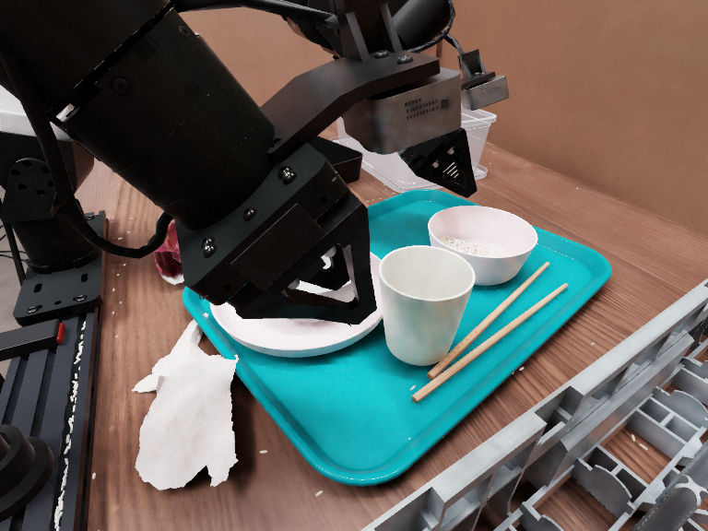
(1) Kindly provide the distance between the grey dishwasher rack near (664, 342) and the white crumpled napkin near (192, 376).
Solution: 13 inches
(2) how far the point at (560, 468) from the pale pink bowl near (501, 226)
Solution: 12 inches
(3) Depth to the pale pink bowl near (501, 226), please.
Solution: 19 inches
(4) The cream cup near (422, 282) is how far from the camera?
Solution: 14 inches
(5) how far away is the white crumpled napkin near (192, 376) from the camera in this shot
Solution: 12 inches
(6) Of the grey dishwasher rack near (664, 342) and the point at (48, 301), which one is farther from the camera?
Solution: the point at (48, 301)
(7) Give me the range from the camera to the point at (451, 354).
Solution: 14 inches
